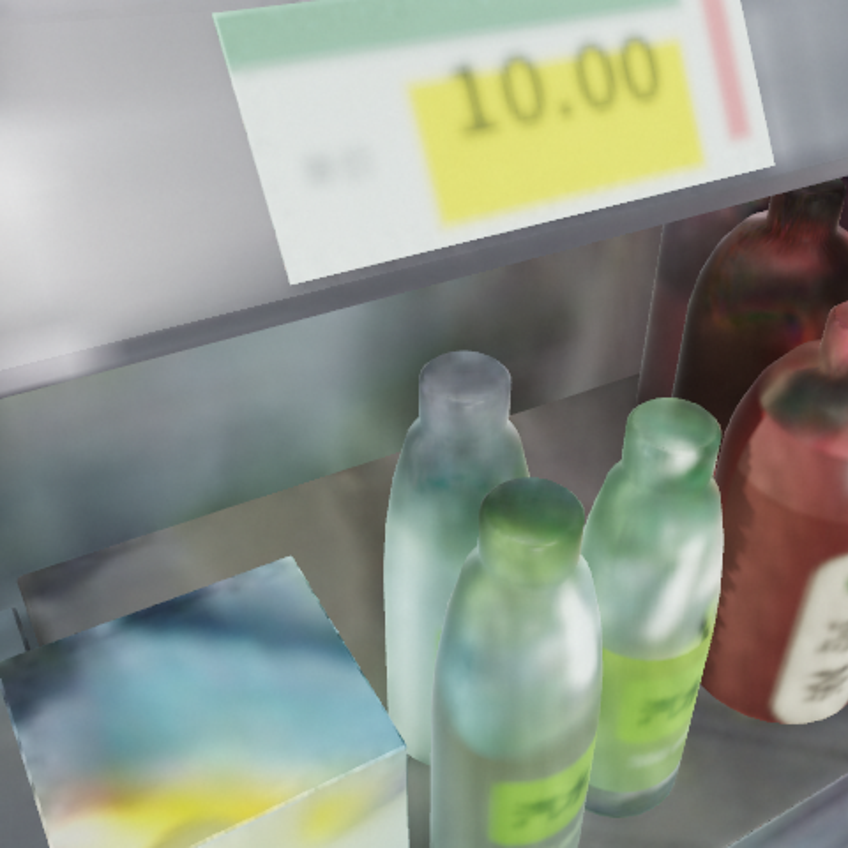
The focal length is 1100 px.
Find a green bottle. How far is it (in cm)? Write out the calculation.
Pixel: (486, 767)
Edges: (434, 661), (602, 663)
Size in the image = sqrt((602 - 434)^2 + (663 - 661)^2) = 168 px
Real size: about 5.5 cm
Distance = focal length * real size / size in the image = 1100 * 5.5 / 168 = 36.0 cm
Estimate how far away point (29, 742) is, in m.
0.35
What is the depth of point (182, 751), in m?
0.35
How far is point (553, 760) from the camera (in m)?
0.37
